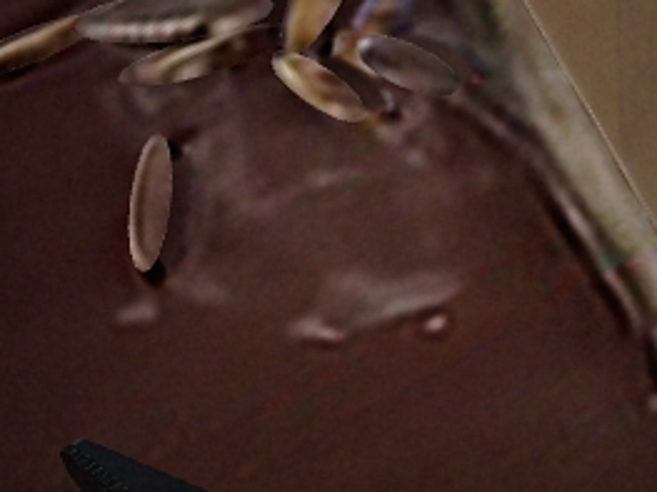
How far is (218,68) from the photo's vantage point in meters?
0.606

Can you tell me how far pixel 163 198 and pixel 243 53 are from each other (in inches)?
1.09

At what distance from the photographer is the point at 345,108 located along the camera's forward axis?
0.600 meters

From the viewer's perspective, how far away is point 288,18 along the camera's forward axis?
0.605 metres

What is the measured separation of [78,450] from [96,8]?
25.1 cm

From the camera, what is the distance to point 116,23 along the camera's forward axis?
60.2cm

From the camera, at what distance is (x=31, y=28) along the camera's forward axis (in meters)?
0.604

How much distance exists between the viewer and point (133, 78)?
23.73 inches

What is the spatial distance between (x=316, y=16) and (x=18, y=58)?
44 mm

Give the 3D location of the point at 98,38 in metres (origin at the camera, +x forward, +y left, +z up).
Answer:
(0.603, 0.034, 0.031)

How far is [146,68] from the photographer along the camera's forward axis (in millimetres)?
603

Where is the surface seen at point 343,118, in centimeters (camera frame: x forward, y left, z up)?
(60.1, -0.2, 1.9)

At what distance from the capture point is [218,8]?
0.604m

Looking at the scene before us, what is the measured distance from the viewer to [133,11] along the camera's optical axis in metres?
0.603

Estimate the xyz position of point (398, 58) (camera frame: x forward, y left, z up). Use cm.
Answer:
(60.6, -1.0, 2.8)
